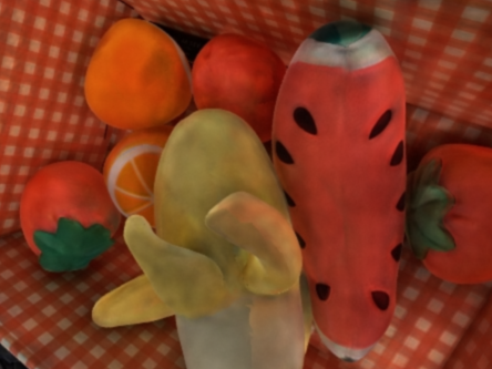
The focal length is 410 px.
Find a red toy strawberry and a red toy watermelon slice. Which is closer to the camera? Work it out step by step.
Red toy strawberry: pixel (84, 221), depth ≈ 19.6 cm
Red toy watermelon slice: pixel (340, 208), depth ≈ 15.4 cm
Depths: 15.4 < 19.6
Answer: red toy watermelon slice
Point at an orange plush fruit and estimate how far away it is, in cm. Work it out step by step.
Position in the image: (115, 91)
Endpoints: (98, 117), (174, 41)
Size in pixels = √((174 − 98)² + (117 − 41)²) = 107 px
Physical size ≈ 5.2 cm
Distance from the camera = focal length × physical size ÷ size in pixels = 410 × 5.2 ÷ 107 = 19.9 cm
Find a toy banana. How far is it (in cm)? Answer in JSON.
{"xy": [250, 325], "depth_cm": 15.2}
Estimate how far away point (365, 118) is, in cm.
13.4
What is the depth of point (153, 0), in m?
0.196
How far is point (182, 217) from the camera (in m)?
0.164
